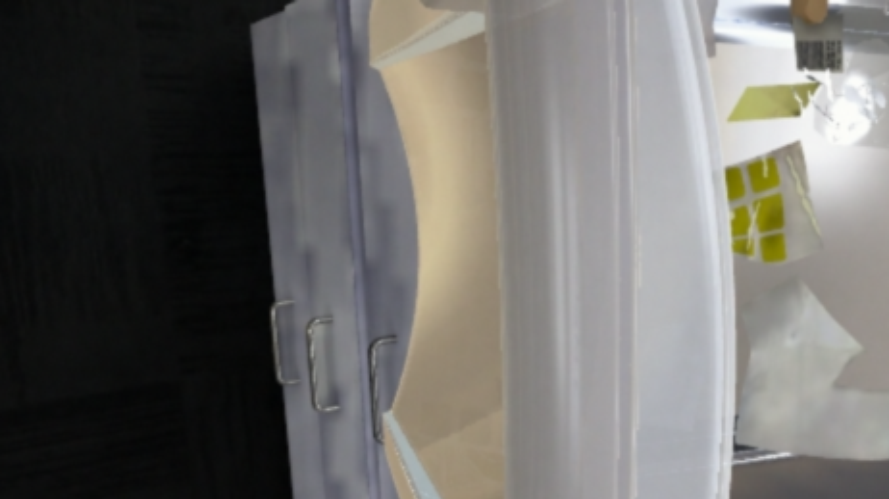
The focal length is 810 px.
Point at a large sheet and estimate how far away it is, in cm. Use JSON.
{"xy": [772, 405], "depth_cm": 43.0}
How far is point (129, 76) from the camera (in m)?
1.01
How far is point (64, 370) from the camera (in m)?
1.02
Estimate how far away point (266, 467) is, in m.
1.20
